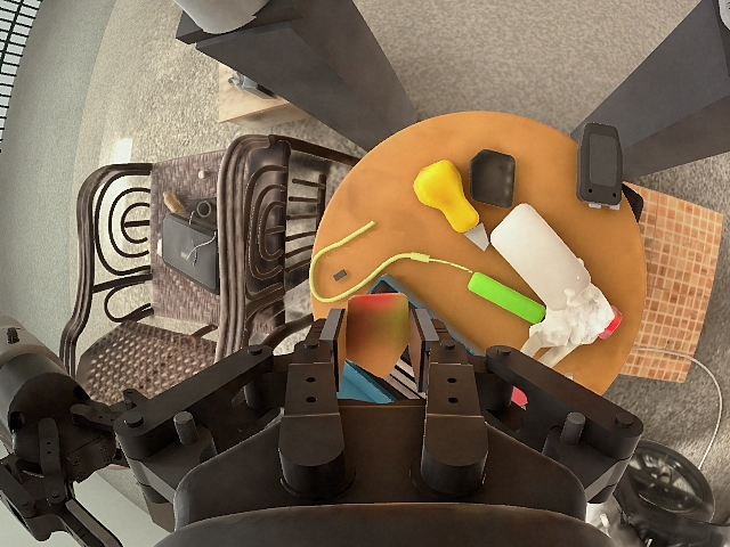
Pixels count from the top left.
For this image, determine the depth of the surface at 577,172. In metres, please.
0.239 m from the camera.
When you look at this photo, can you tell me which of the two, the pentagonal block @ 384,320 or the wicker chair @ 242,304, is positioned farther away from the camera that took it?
The wicker chair is farther.
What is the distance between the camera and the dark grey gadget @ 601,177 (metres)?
Its depth is about 0.224 m.
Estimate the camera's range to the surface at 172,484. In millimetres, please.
I'd say 59 mm.
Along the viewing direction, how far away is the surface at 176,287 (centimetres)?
The surface at 176,287 sits about 93.4 cm away.
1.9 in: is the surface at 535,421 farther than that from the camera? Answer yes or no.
Yes
